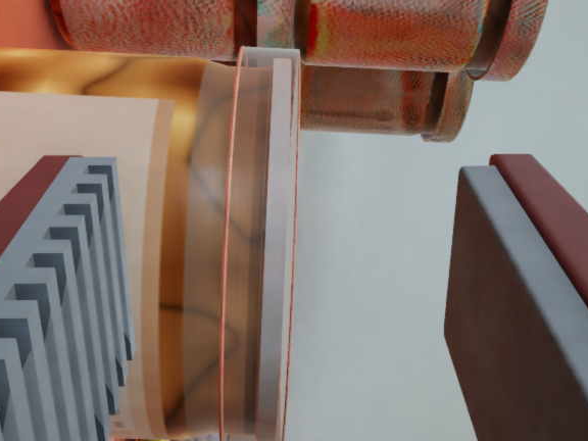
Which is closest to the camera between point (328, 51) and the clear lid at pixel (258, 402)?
The clear lid at pixel (258, 402)
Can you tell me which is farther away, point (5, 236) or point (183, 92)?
Point (183, 92)
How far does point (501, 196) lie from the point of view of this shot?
63 millimeters
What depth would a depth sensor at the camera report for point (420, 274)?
671 millimeters
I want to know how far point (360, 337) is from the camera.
676 millimeters
